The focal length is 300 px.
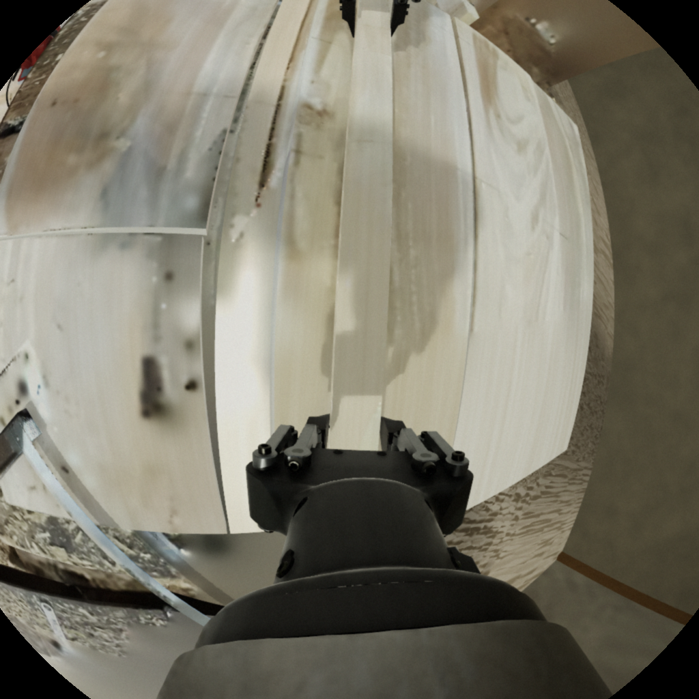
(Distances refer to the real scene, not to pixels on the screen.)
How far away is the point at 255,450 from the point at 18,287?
26.7cm

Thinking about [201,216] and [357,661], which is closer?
[357,661]

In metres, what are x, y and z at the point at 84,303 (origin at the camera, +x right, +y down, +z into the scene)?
(-0.214, -0.037, 0.173)

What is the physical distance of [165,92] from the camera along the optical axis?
6.65 inches

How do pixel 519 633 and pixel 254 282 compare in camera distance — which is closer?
pixel 519 633

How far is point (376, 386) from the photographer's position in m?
0.20

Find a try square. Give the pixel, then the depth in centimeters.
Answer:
(24, 436), 13.7 centimeters

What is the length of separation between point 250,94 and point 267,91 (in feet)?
0.06

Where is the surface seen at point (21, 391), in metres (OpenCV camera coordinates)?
(-0.289, 0.037, 0.147)

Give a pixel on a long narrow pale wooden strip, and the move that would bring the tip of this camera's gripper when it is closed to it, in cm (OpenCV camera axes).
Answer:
[349,371], offset (-0.4, -3.7, -2.4)

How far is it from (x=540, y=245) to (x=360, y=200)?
13.07 inches

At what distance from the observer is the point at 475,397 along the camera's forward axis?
326mm

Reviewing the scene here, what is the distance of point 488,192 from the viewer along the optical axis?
311mm

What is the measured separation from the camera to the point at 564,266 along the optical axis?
40.3 centimetres

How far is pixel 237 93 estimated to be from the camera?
198 mm

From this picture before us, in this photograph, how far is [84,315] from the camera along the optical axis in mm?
174

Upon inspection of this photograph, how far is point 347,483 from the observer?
81mm

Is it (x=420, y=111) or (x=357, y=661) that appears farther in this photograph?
(x=420, y=111)

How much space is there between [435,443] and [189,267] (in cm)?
21.4
